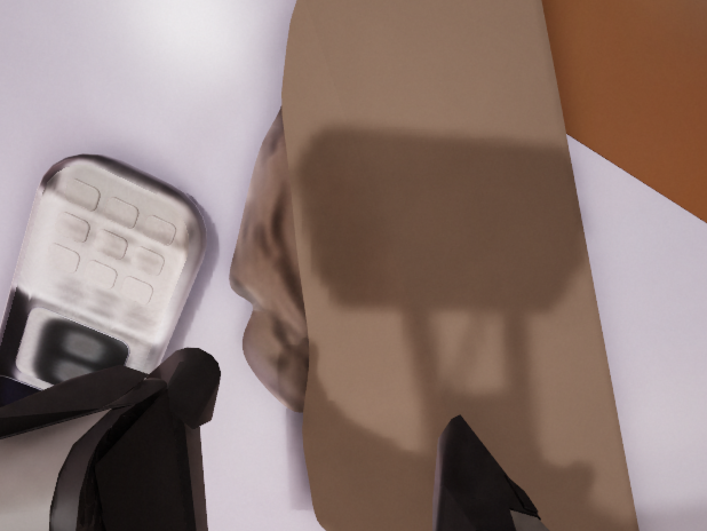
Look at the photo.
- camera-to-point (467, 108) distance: 10 cm
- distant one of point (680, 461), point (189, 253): point (680, 461)
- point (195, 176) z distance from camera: 11 cm
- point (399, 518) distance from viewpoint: 13 cm
